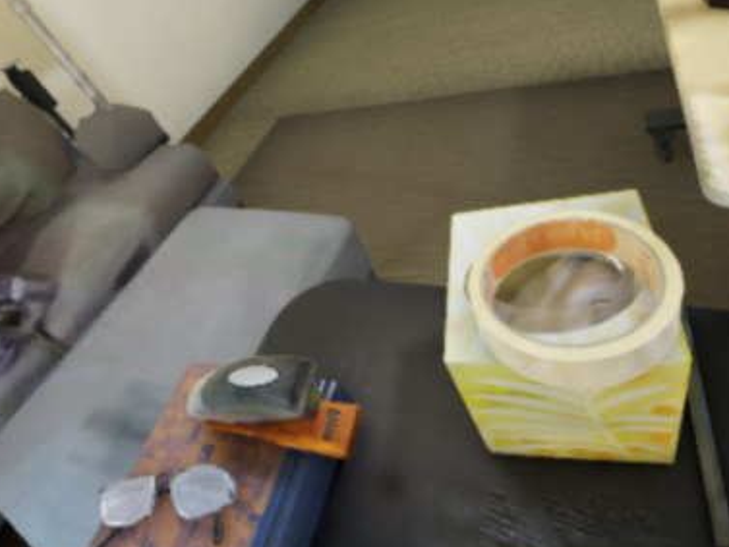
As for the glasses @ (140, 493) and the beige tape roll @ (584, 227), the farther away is the glasses.
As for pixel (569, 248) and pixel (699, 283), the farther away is pixel (699, 283).
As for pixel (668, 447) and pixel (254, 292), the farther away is pixel (254, 292).
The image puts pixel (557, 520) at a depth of 12 inches.
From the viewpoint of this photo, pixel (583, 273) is 11 inches away.
